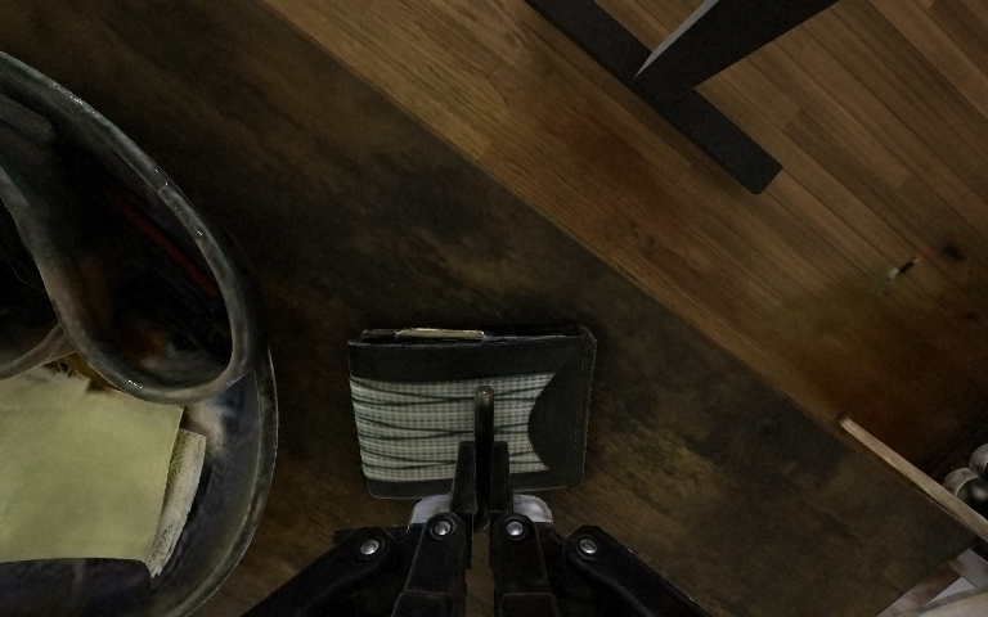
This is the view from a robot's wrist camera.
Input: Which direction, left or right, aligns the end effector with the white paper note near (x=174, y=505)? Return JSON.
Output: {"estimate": "left"}
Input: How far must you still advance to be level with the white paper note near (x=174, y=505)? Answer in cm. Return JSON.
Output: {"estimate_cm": 3.4}
